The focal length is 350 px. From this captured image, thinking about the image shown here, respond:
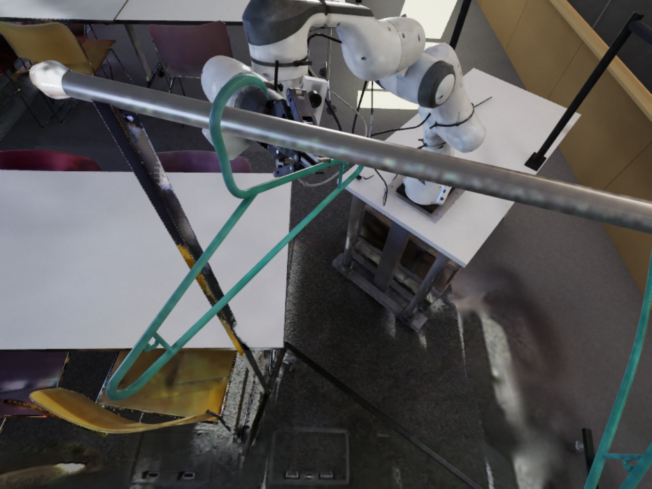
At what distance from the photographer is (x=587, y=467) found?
1428 mm

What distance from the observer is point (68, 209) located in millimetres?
1332

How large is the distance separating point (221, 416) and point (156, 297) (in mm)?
484

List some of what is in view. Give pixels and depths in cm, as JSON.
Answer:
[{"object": "green coat hanger", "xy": [220, 146], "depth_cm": 26.1}, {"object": "clothes rack", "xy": [544, 187], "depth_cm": 27.6}]

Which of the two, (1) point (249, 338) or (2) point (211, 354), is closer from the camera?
(1) point (249, 338)

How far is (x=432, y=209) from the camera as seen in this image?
134.1 centimetres

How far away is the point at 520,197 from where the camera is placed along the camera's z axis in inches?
11.13

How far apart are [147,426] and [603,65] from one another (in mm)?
1839

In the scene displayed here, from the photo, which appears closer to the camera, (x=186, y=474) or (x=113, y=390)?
(x=113, y=390)

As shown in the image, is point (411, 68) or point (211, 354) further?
point (211, 354)

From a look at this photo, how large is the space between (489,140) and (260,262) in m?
1.56

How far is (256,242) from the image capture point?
1276 mm

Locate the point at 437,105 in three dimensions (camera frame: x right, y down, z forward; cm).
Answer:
(26.2, -32.8, 82.0)

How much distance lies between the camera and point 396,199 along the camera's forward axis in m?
1.41

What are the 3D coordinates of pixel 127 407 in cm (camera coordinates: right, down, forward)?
(-71.9, 58.8, 125.5)

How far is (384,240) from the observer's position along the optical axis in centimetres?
194.2

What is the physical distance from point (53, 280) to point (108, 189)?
1.365 feet

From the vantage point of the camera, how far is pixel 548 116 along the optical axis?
174.7cm
